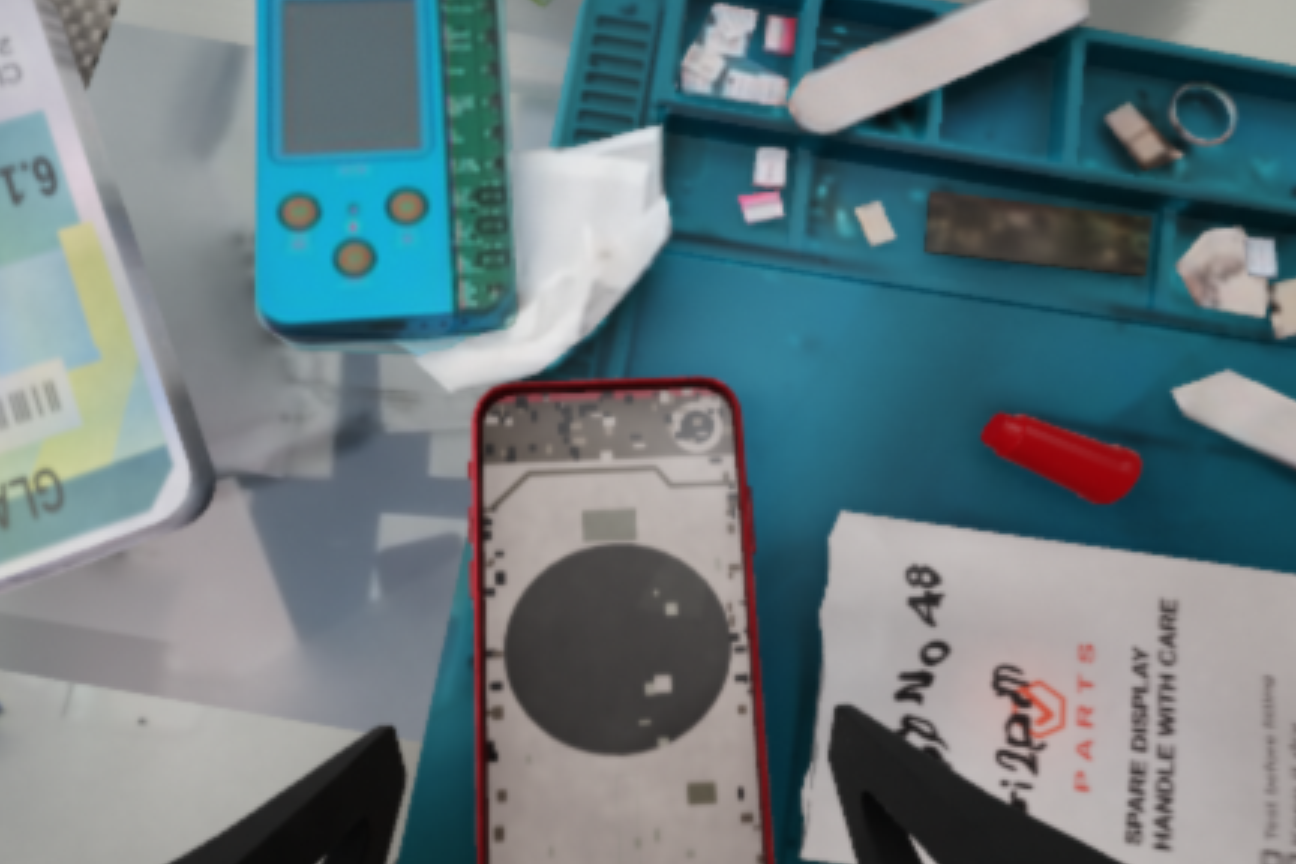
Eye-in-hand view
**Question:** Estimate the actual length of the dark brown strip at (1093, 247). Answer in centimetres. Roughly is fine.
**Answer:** Approx. 7 centimeters.

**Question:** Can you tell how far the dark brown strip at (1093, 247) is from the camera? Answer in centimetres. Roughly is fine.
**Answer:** Approx. 16 centimeters.

